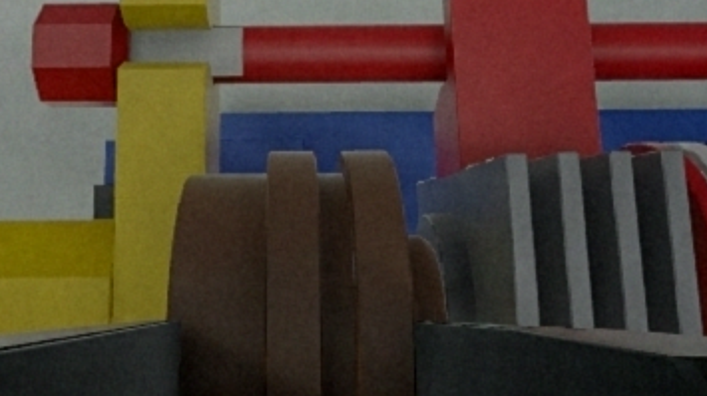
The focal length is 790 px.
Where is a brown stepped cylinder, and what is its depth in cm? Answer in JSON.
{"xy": [329, 381], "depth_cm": 8.2}
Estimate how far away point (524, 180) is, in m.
0.114
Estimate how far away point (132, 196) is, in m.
0.139
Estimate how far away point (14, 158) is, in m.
0.319
